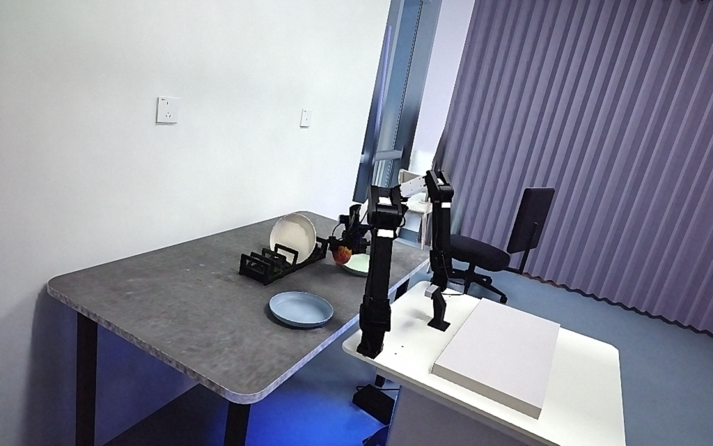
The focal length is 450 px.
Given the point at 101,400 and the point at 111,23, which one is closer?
the point at 111,23

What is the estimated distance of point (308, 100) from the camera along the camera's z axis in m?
2.214

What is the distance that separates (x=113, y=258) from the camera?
4.835ft

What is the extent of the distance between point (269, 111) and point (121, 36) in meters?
0.750

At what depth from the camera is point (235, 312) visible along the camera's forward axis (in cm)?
130.5

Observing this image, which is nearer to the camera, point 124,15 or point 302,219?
point 124,15

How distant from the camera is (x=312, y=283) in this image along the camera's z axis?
1.595 m

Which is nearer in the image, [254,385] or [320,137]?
[254,385]

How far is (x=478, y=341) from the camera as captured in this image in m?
1.323

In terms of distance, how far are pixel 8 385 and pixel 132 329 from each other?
19.55 inches

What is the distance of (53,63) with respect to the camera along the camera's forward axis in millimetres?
1143

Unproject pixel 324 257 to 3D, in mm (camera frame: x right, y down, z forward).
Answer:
(-133, 142, 1834)

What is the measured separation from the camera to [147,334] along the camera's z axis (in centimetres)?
112.3

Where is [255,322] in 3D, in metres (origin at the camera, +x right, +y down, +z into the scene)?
(-0.287, 0.283, 1.275)

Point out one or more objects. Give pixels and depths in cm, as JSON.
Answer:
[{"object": "blue plate", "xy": [302, 315], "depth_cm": 135.4}, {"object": "black plate rack", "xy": [277, 268], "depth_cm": 158.6}]

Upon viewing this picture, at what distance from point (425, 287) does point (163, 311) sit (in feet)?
3.107

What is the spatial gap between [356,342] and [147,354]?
95.3cm

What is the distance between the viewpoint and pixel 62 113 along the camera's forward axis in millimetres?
1196
